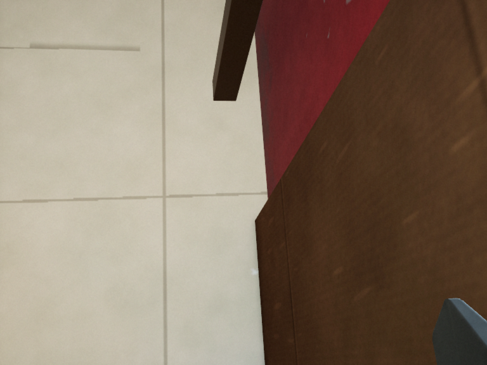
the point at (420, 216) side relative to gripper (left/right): Right
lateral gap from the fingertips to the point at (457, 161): Right: 13 centimetres
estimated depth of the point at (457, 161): 29 centimetres
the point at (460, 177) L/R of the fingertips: Right
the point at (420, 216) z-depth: 33 centimetres
